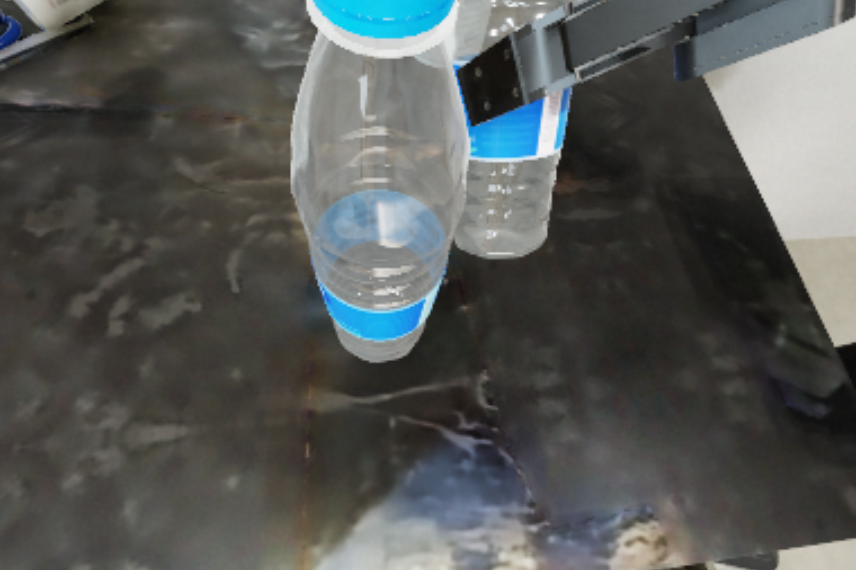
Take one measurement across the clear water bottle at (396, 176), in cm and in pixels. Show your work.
Actual size ~ 5.3 cm
Opposite edges: (290, 170), (466, 181)
Size in pixels = sqrt((466 - 290)**2 + (181 - 170)**2) = 176 px
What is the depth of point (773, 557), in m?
0.810
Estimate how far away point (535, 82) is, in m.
0.152
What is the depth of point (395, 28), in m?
0.071
